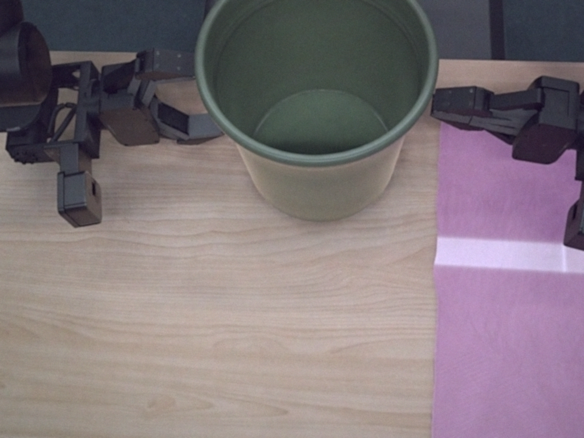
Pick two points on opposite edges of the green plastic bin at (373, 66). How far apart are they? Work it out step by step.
True span ~ 18.6 cm
Opposite edges: (207, 111), (424, 111)
Apparent span = 424 - 207 = 217 px
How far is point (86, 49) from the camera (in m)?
1.688
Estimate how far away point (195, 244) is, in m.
0.826
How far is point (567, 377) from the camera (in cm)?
74.6
